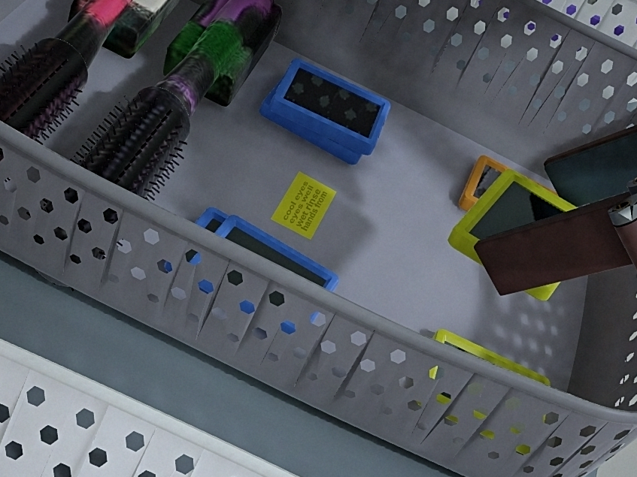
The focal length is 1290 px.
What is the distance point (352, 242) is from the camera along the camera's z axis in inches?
22.22

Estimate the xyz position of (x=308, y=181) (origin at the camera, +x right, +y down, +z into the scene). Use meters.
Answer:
(-0.004, -0.026, 0.583)

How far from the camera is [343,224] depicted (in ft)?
1.87

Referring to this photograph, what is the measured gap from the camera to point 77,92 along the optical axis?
21.51 inches

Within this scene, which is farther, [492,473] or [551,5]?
[551,5]

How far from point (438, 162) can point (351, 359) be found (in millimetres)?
211

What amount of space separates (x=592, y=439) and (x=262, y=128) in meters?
0.23

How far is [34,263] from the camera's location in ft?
1.55

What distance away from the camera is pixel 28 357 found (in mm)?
359

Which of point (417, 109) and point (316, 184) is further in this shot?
point (417, 109)

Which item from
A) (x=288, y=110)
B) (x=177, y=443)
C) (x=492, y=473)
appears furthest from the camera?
(x=288, y=110)

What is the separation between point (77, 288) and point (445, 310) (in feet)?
0.54

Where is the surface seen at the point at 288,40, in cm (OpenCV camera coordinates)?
(-1.5, -10.0, 65.7)

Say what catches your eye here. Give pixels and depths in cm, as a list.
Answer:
- hair brush (130, 13): 59.7 cm
- blue mirror (333, 110): 60.7 cm

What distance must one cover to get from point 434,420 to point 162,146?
161 mm

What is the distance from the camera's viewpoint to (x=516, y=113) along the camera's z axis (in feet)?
2.14

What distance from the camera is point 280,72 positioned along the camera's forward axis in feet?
2.10

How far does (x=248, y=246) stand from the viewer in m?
0.52
